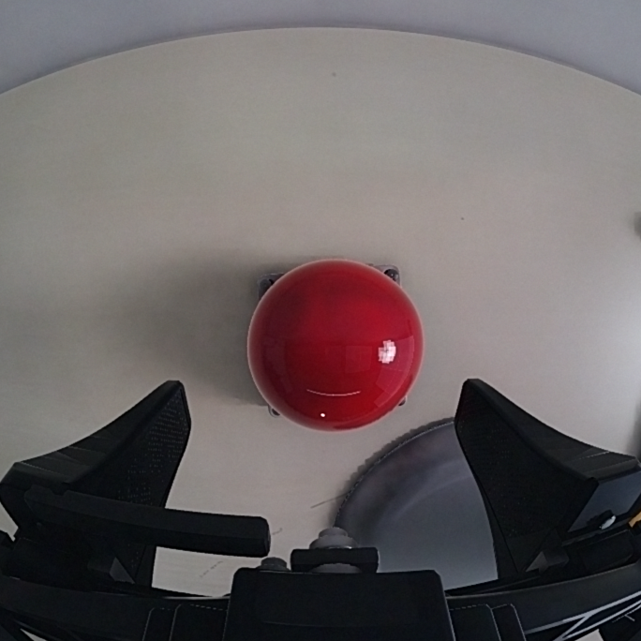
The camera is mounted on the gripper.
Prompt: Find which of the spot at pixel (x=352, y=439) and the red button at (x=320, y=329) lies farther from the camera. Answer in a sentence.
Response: The spot at pixel (x=352, y=439) is further.

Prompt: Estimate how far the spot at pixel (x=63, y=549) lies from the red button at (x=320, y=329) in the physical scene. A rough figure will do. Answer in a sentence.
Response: I'd say 5 inches.

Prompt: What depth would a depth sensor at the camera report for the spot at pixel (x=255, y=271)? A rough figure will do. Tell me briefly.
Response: 9 inches or so.

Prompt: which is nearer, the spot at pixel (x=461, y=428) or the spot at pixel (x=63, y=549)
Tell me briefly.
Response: The spot at pixel (x=63, y=549), by the look of it.

